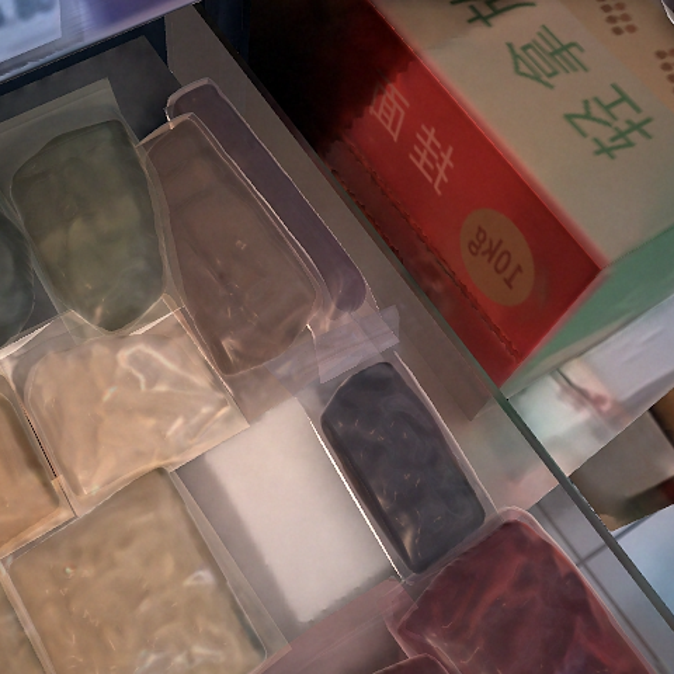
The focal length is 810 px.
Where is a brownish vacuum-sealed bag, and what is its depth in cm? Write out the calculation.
Pixel: (238, 308)
Opposite edges: (174, 296), (280, 223)
Size in pixels = sqrt((280 - 174)^2 + (296 - 223)^2) = 129 px
True size: about 8.2 cm
Depth = focal length * true size / size in pixels = 810 * 8.2 / 129 = 51.5 cm
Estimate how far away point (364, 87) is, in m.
0.523
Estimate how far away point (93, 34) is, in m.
0.230
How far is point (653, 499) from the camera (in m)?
0.990
